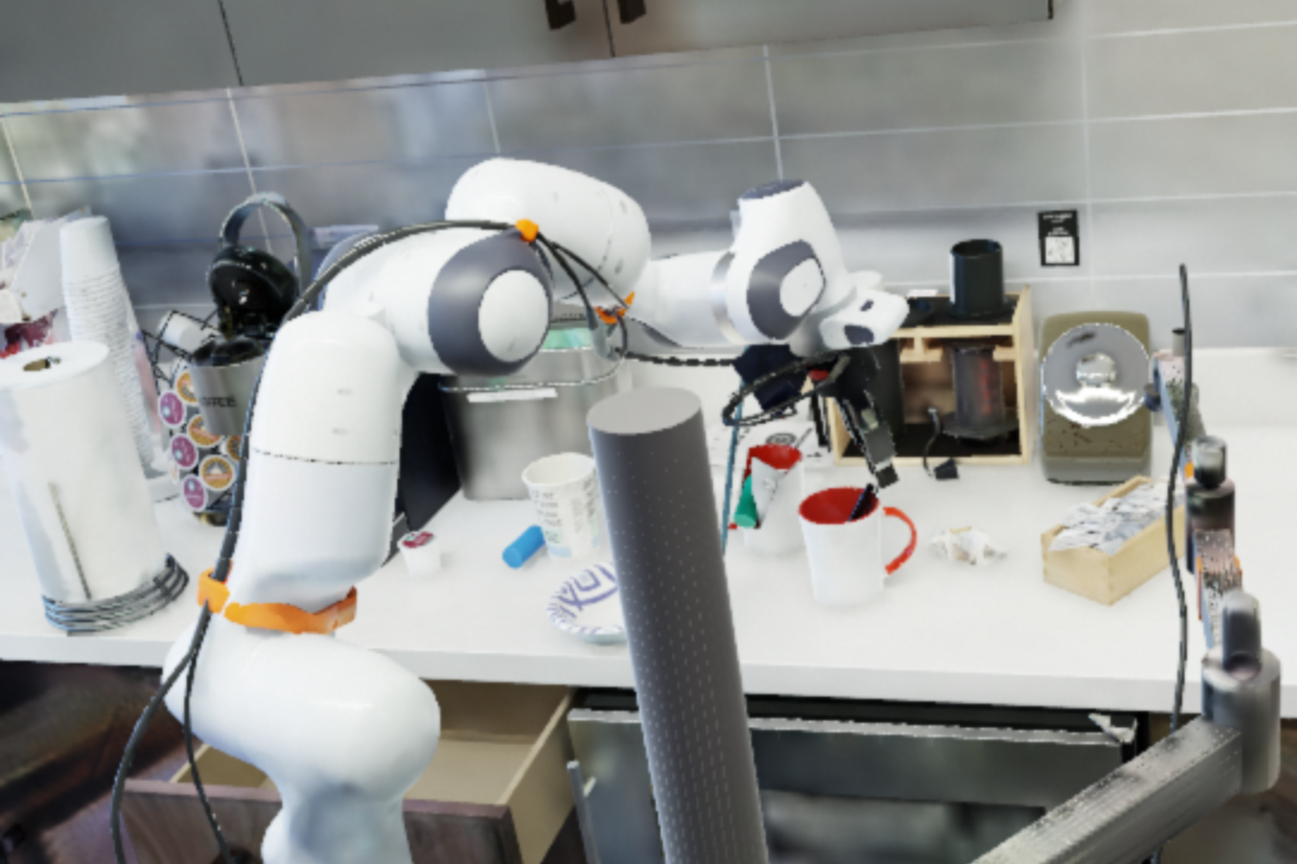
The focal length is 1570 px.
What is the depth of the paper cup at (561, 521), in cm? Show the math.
Actual size: about 13.3 cm
Opposite edges: (557, 454), (564, 562)
Size in the image = sqrt((564 - 557)^2 + (562 - 454)^2) = 108 px
Distance from the camera = focal length * actual size / size in the image = 1570 * 13.3 / 108 = 193.3 cm
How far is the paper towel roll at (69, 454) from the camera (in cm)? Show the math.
Actual size: about 31.2 cm
Opposite edges: (39, 347), (110, 597)
Size in the image = sqrt((110 - 39)^2 + (597 - 347)^2) = 260 px
Distance from the camera = focal length * actual size / size in the image = 1570 * 31.2 / 260 = 188.4 cm
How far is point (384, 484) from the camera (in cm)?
117.8
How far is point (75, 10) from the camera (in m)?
1.85
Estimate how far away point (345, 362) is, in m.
1.15
